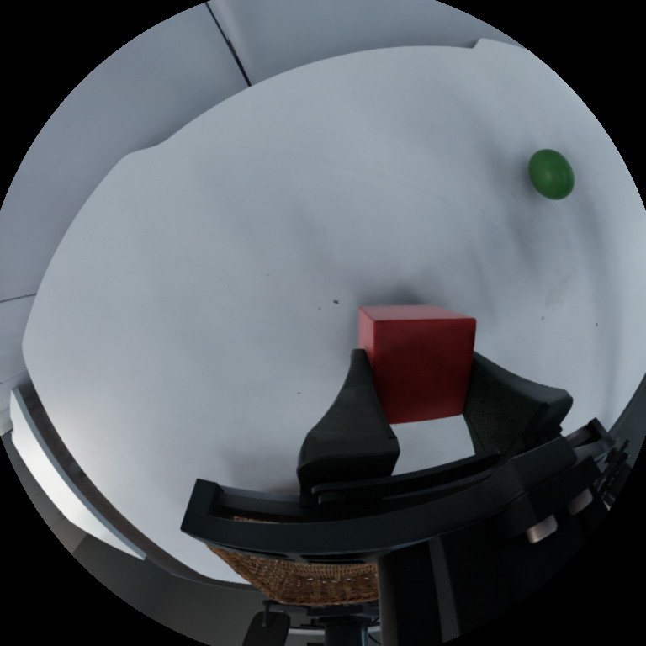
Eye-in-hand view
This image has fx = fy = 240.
The depth of the red cube at [410, 361] is 93 mm.
Between the spot at pixel [464, 450] and the green ball at [541, 169], the one that lies farther from the camera is the spot at pixel [464, 450].
From the lens, the spot at pixel [240, 495] is about 54 mm away.
